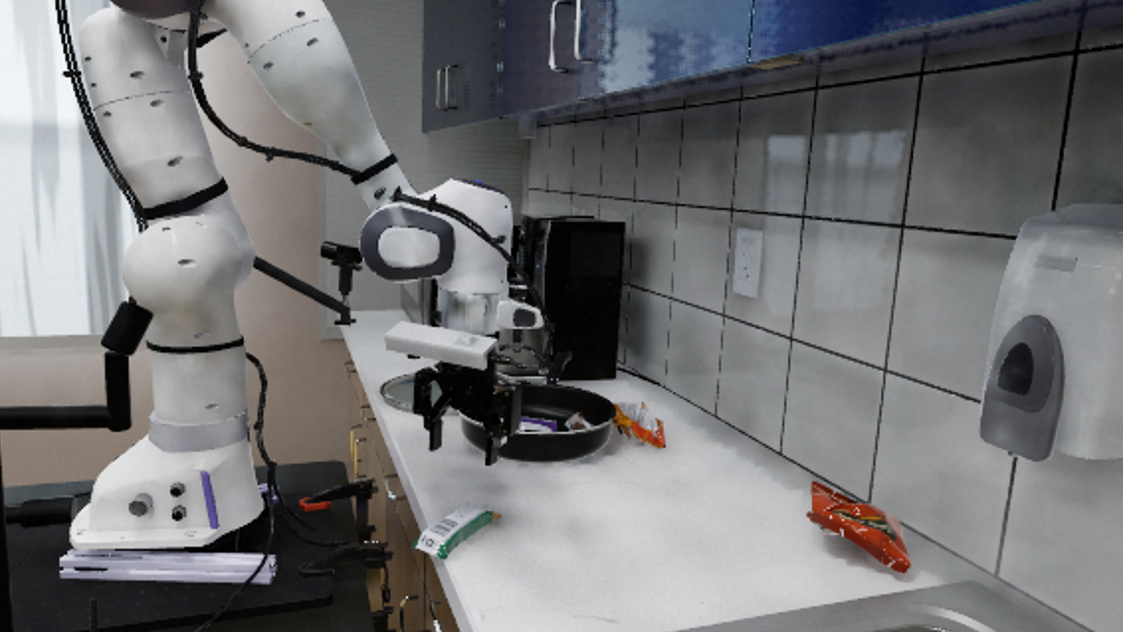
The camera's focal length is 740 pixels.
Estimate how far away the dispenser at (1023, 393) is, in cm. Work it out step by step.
True size ≈ 14.0 cm
Edge pixels: (1014, 453), (1037, 315)
Size in the image = √((1037 - 1014)² + (453 - 315)²) = 140 px
Depth = focal length · true size / size in the image = 740 · 14.0 / 140 = 74.0 cm
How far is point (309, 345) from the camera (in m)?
2.571
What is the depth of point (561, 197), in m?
2.216
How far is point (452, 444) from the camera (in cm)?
126.2
